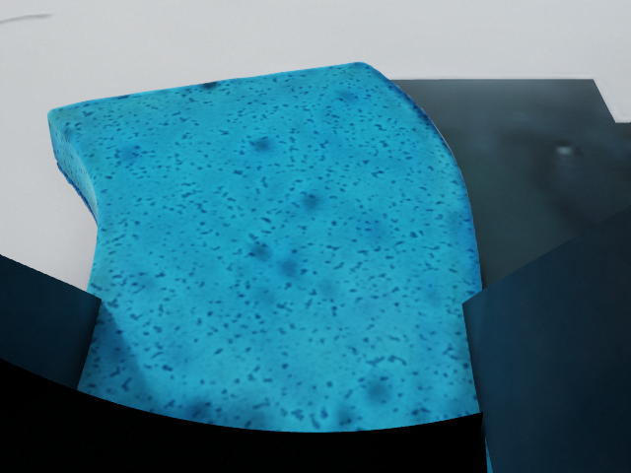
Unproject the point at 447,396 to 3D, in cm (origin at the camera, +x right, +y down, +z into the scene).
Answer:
(1.8, 2.2, 9.9)

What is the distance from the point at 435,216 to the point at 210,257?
1.53 inches

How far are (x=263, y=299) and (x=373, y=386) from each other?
0.02 metres

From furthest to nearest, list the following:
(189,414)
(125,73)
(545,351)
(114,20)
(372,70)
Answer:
1. (114,20)
2. (125,73)
3. (372,70)
4. (189,414)
5. (545,351)

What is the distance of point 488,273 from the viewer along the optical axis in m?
0.15

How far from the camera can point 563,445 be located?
69 mm

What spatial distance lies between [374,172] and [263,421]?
52mm

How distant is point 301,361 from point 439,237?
34 mm

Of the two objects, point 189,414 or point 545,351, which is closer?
point 545,351

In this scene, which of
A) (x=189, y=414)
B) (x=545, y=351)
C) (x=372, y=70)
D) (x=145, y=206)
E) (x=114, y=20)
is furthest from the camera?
(x=114, y=20)

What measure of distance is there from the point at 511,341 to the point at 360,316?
2.7 cm

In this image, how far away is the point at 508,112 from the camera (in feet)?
0.64

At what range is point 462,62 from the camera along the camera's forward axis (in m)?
0.22

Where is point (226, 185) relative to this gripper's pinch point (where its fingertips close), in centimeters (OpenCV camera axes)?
(-1.0, -2.4, 0.8)

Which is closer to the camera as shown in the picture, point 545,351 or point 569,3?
point 545,351

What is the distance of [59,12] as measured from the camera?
24.5 centimetres

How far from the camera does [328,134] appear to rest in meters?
0.13

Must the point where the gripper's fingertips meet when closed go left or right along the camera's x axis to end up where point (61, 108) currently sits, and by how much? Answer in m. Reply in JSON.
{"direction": "left", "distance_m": 0.043}

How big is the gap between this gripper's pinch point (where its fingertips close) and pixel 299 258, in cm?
1.2

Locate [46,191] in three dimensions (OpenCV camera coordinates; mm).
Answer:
(-63, -11, 167)

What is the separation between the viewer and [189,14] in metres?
0.24

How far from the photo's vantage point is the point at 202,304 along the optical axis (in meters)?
0.10

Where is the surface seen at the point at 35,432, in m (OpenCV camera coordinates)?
(-0.007, 0.005, 0.017)

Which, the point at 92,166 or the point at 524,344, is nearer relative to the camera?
the point at 524,344

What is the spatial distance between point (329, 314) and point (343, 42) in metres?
0.14

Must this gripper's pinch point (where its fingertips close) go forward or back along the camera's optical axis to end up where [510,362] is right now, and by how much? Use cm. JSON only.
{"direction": "back", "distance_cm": 2.9}

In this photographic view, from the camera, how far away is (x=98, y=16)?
9.56 inches
